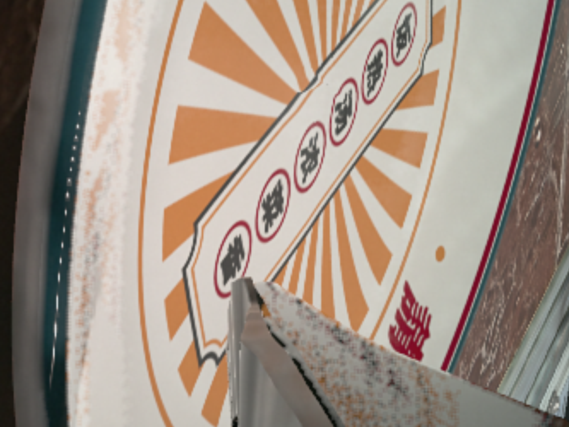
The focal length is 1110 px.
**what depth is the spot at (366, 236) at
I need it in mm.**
Roughly 204mm.

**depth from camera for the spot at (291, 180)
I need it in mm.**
Roughly 166mm.

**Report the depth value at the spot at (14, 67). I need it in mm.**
Roughly 112mm.

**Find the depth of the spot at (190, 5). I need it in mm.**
Roughly 125mm.

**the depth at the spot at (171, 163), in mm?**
Roughly 130mm.

